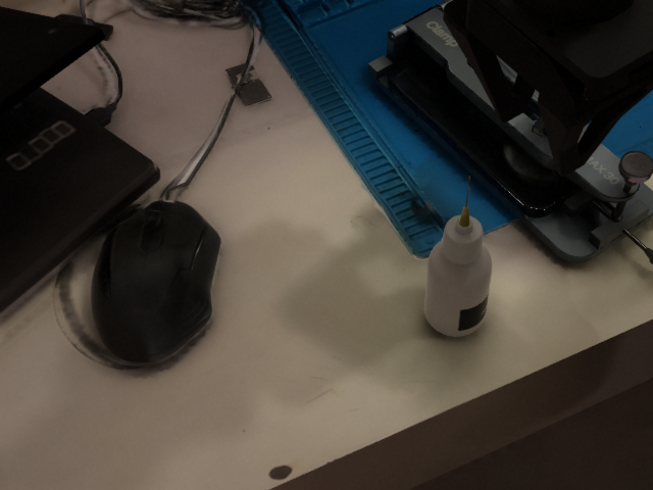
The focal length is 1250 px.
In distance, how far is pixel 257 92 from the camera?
846 millimetres

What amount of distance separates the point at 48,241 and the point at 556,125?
0.340 m

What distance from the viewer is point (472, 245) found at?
66.8 cm

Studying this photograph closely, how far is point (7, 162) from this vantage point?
782 mm

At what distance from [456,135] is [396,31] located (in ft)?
0.269

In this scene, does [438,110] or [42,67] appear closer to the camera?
[42,67]

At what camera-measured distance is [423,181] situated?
2.610 ft

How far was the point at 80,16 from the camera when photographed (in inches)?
34.99

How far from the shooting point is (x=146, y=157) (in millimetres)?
782

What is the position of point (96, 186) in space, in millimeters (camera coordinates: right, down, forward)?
(-141, -36, 768)

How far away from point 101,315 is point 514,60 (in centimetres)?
30.3

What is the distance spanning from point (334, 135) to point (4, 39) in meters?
0.217

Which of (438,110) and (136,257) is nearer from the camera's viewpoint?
(136,257)

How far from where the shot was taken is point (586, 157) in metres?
0.590

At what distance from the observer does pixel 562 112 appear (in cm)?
51.8

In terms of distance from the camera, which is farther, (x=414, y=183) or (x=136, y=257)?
(x=414, y=183)

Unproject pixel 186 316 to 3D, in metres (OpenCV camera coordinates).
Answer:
(-0.080, 0.041, 0.716)
